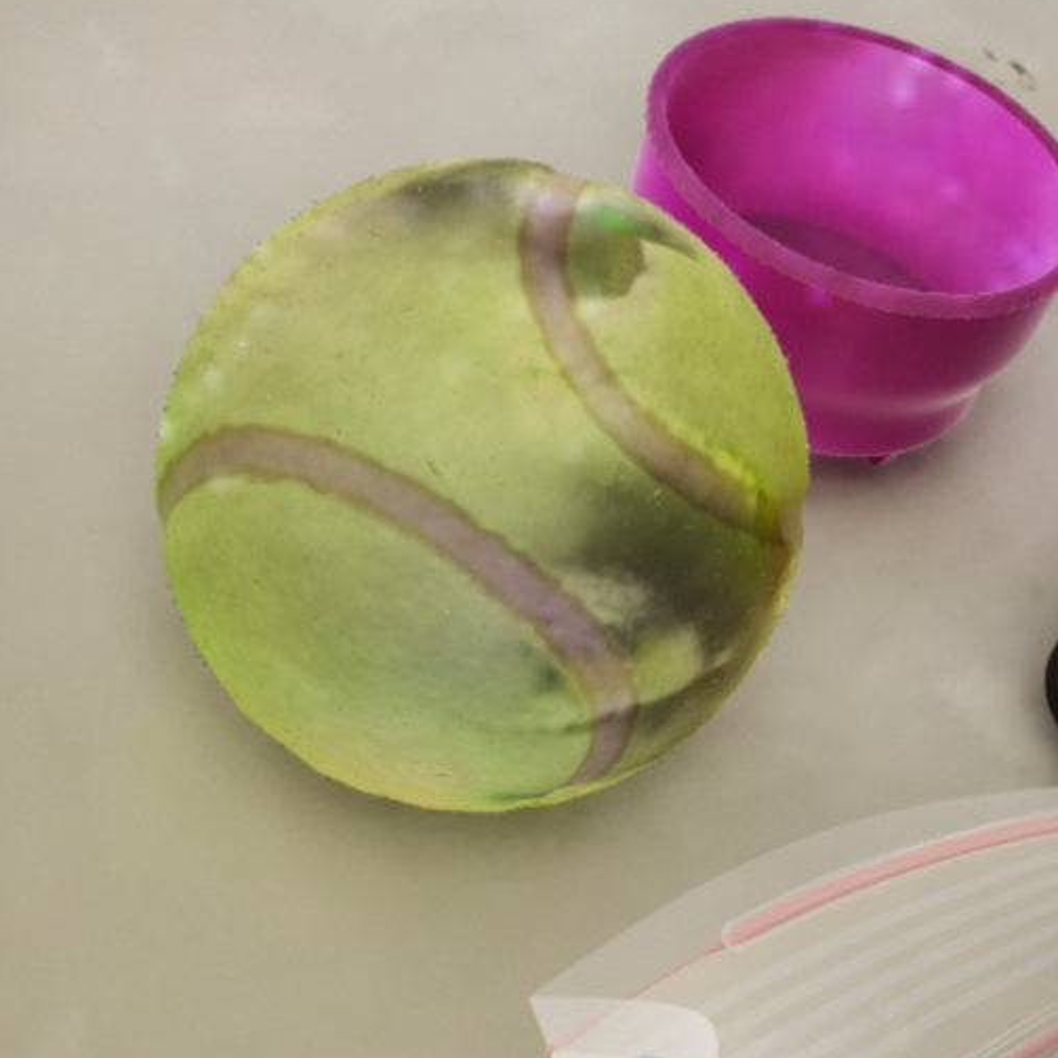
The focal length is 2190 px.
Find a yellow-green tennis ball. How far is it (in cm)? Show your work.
Pixel: (432, 611)
Edges: (168, 396), (794, 575)
Span in the image = sqrt((794 - 168)**2 + (575 - 396)**2) = 651 px
Real span ~ 5.9 cm
Depth = focal length * real span / span in the image = 2190 * 5.9 / 651 = 19.8 cm
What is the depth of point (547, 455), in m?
0.185
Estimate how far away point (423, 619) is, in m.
0.185
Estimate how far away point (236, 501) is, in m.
0.190
